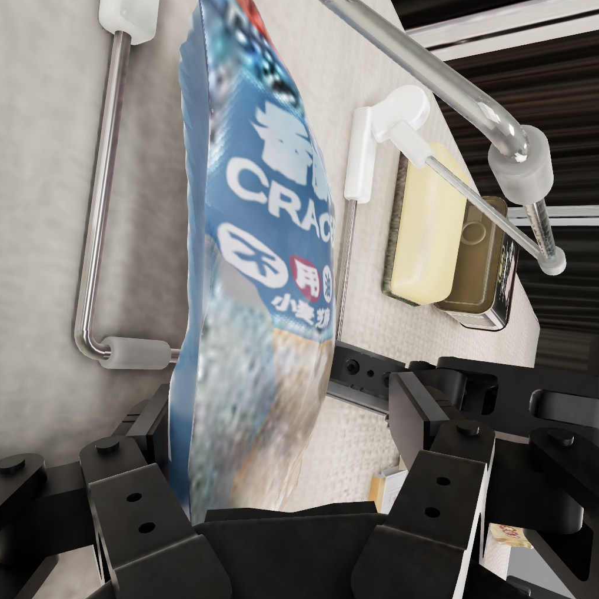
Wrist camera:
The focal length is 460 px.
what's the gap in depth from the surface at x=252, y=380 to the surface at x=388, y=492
21.1 cm

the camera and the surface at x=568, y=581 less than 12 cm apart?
yes

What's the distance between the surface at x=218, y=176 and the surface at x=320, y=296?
4.2 cm

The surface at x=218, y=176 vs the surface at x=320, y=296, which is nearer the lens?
the surface at x=218, y=176

